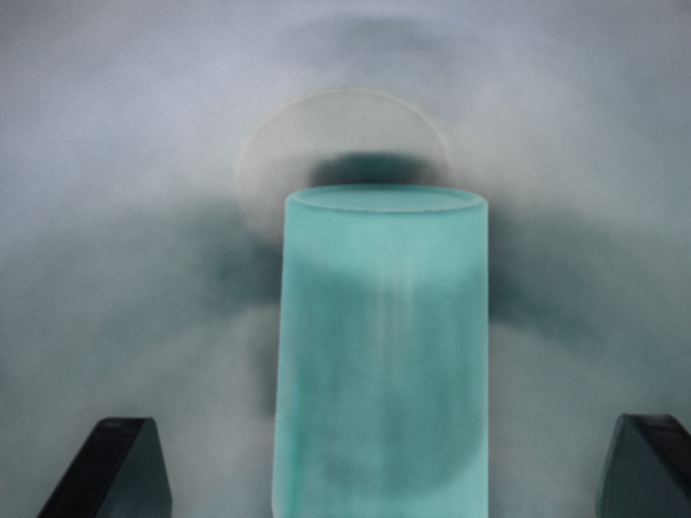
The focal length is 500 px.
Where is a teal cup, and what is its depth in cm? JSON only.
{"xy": [349, 373], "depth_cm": 8.3}
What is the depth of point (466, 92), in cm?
9.5
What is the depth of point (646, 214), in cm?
9.3
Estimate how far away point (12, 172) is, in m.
0.076
